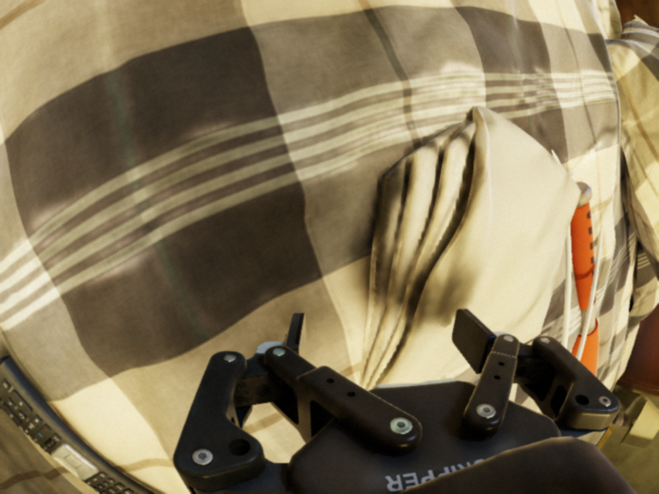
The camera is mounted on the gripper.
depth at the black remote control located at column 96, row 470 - 11.7cm
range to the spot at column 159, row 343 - 13.0cm
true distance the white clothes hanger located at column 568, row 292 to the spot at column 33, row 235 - 42.2cm
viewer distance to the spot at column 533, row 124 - 20.7cm
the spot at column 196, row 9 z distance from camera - 10.7cm
